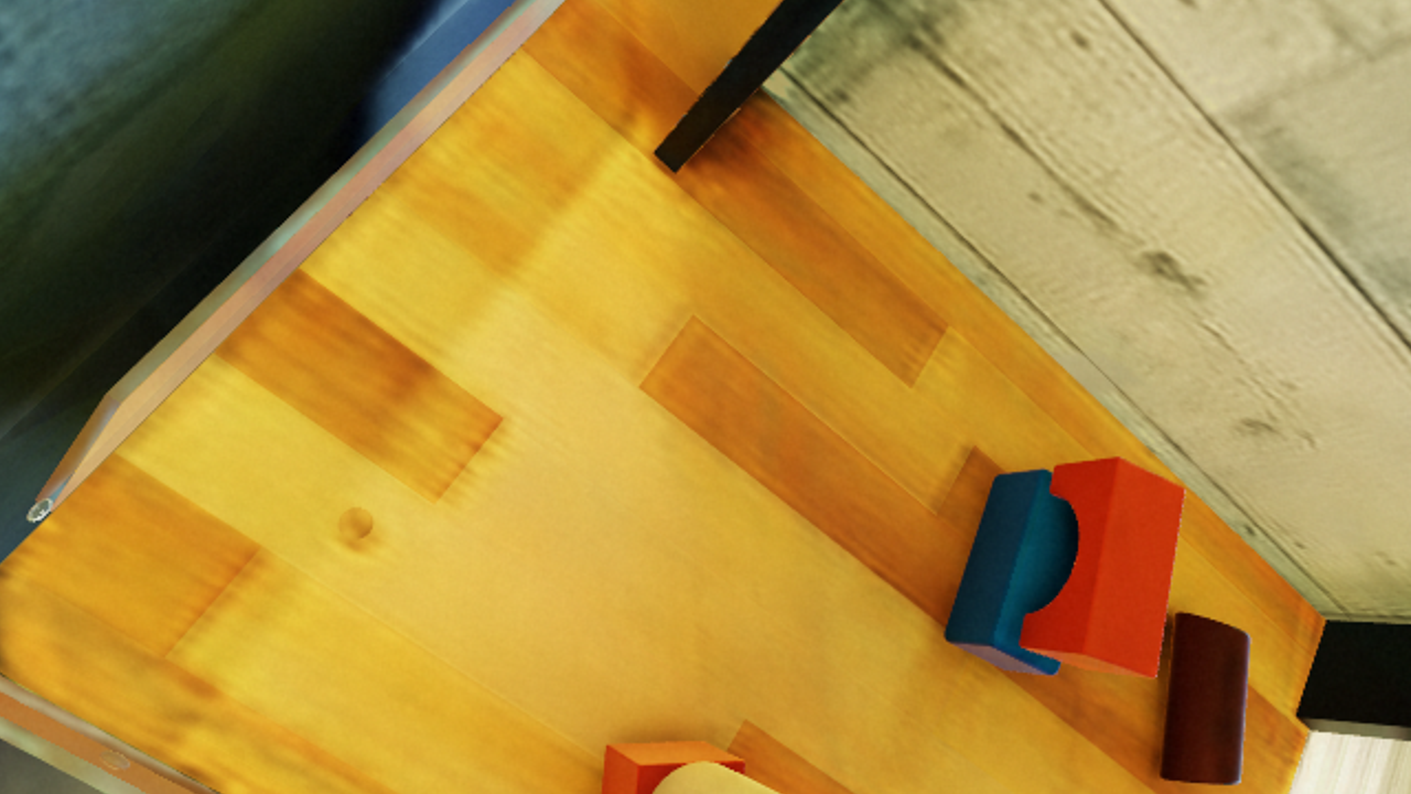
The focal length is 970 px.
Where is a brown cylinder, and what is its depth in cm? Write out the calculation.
Pixel: (1207, 684)
Endpoints: (1199, 782), (1214, 620)
Size in pixels = √((1214 − 1199)² + (782 − 620)²) = 163 px
Actual size ≈ 5.6 cm
Depth = focal length × actual size / size in pixels = 970 × 5.6 / 163 = 33.3 cm
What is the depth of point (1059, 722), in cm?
34.1
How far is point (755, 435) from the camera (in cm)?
30.2
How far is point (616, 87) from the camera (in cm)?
29.8
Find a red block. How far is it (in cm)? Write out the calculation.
Pixel: (1125, 561)
Endpoints: (1086, 669), (1121, 456)
Size in pixels = √((1121 − 1086)² + (669 − 456)²) = 216 px
Actual size ≈ 6.5 cm
Depth = focal length × actual size / size in pixels = 970 × 6.5 / 216 = 29.2 cm
